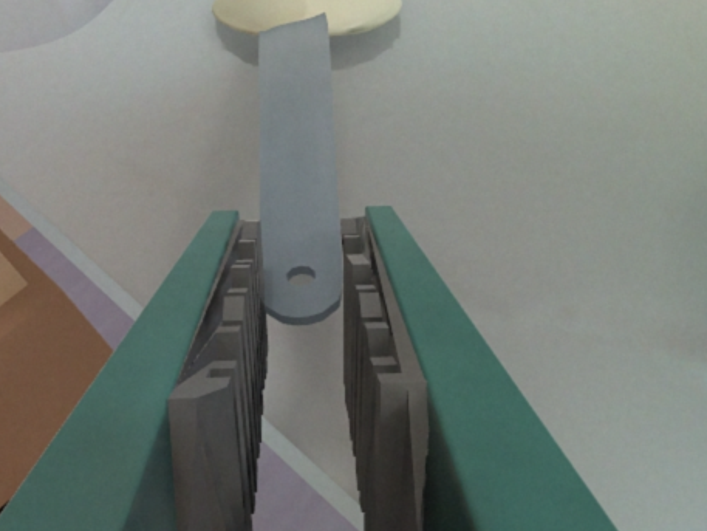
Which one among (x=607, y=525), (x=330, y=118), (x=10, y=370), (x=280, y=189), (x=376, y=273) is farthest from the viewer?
(x=10, y=370)

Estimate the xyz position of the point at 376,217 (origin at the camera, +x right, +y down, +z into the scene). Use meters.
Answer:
(0.003, -0.007, 0.074)

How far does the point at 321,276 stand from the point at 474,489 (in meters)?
0.055

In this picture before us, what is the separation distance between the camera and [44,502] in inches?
1.13

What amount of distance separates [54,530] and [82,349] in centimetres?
44.0

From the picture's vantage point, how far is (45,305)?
352 millimetres

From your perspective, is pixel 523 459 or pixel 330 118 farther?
pixel 330 118

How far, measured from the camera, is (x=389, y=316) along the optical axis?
0.050 m

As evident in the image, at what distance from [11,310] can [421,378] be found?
38.9 centimetres

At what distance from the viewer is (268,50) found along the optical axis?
0.531ft

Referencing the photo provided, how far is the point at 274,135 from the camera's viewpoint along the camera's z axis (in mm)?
119

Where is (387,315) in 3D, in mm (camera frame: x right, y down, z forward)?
(3, 5, 51)

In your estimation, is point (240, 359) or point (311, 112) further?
point (311, 112)

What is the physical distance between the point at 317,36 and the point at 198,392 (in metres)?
0.156

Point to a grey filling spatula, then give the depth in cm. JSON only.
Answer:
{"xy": [302, 107], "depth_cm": 13.0}

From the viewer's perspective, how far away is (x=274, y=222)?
0.094m

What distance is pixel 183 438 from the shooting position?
0.037 meters

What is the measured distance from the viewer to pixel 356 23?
183 millimetres
